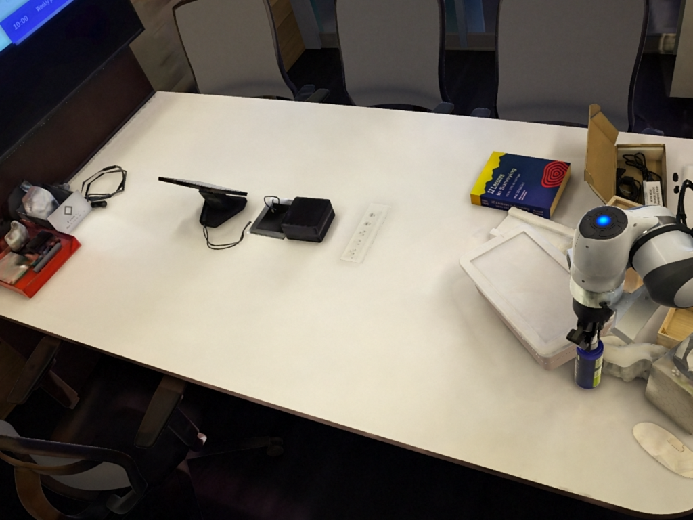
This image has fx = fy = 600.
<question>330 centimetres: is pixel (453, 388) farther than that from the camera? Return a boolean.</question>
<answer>False</answer>
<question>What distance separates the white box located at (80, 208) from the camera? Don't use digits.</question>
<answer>Two hundred fourteen centimetres.</answer>
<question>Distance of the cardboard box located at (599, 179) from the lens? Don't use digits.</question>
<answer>One hundred fifty-four centimetres.</answer>
